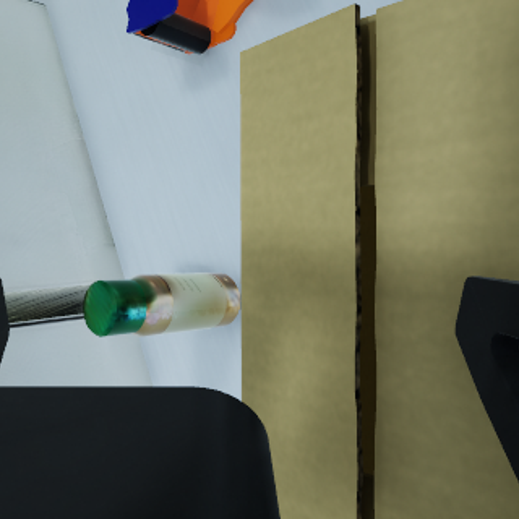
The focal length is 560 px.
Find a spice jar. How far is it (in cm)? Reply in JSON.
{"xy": [193, 307], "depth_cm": 33.6}
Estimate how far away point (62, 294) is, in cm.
43.1
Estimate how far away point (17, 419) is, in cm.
3.8
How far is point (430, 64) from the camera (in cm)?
15.5
